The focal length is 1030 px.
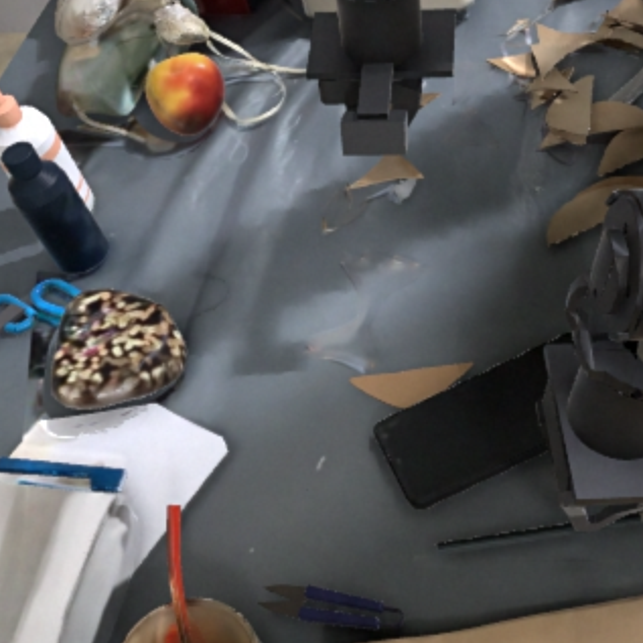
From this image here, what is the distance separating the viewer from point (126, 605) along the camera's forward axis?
2.321 feet

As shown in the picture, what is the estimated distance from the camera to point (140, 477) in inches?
30.33

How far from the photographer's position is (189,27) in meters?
0.980

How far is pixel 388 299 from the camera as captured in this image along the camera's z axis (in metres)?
0.824

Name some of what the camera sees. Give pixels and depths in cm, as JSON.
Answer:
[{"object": "dark pencil", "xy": [504, 538], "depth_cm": 65.9}]

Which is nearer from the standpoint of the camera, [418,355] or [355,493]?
[355,493]

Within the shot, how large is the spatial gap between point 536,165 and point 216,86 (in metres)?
0.303

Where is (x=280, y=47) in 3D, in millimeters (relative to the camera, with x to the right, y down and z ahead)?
(-38, -268, 1063)

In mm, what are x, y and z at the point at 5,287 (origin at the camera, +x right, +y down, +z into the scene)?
(-279, -28, 942)

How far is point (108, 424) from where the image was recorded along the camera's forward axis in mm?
810

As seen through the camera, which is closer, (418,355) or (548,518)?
(548,518)

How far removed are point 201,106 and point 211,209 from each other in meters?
0.099

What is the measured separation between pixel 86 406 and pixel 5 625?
0.181 metres

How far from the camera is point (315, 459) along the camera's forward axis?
745 mm

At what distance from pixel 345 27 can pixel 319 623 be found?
1.314 feet

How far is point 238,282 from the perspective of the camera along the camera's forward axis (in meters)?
0.876

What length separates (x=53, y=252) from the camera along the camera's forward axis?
90.9 cm
